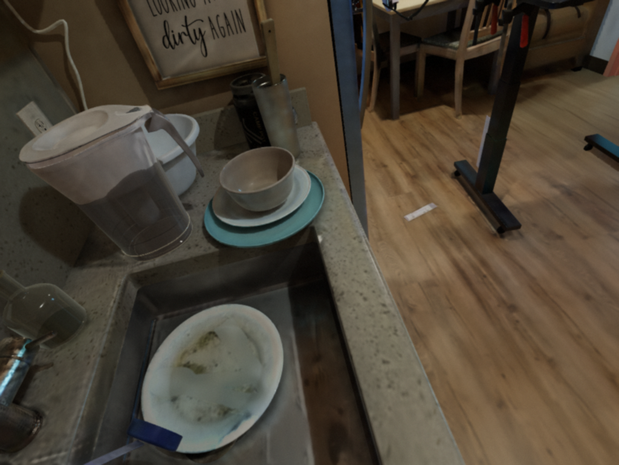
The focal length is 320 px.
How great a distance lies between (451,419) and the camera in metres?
1.098

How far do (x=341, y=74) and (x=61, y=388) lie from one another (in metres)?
0.950

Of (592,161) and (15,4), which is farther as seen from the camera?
(592,161)

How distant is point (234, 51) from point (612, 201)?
6.368 feet

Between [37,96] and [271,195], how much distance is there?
581 millimetres

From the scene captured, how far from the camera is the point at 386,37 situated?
8.952 feet

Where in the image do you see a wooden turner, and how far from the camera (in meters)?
(274,65), 0.663 meters

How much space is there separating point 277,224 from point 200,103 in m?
0.467

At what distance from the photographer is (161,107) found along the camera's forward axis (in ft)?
2.851

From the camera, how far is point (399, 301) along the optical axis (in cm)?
145.5

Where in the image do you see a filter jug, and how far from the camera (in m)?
[159,222], 0.612 m

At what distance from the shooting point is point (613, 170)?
1.786 metres

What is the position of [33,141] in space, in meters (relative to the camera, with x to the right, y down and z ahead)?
(-0.448, -0.148, 0.521)

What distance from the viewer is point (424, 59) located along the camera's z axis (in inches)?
100.37

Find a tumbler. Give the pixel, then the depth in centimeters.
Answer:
(278,122), 74.8 centimeters

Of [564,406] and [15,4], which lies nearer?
[15,4]

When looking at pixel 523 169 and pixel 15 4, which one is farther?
pixel 523 169

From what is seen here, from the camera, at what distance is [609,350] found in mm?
1157

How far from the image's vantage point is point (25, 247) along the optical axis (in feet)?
1.907

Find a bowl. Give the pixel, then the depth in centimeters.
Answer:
[270, 172], 73.9 centimeters

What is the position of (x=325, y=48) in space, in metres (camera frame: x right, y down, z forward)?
(0.042, -0.478, 0.833)

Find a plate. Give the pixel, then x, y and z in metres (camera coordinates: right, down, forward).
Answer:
(211, 356), at (-0.196, 0.248, 0.640)
